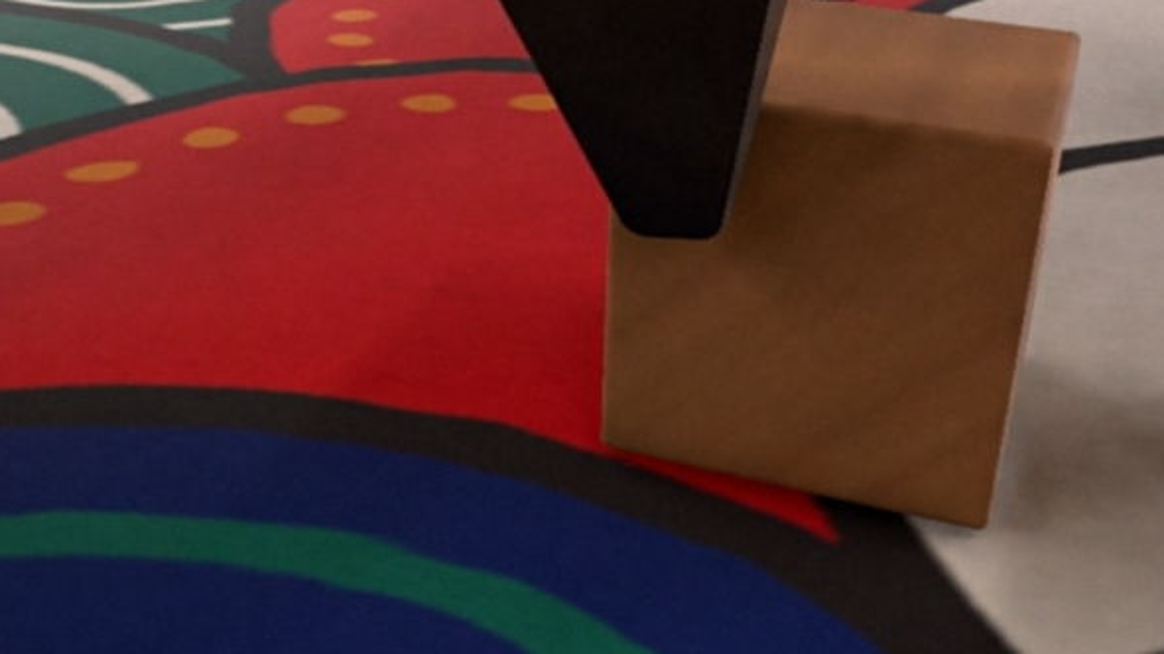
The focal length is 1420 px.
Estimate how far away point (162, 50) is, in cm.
33.8
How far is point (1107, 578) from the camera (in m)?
0.17
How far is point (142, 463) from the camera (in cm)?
17.7
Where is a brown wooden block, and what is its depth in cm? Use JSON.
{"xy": [794, 347], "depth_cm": 17.0}
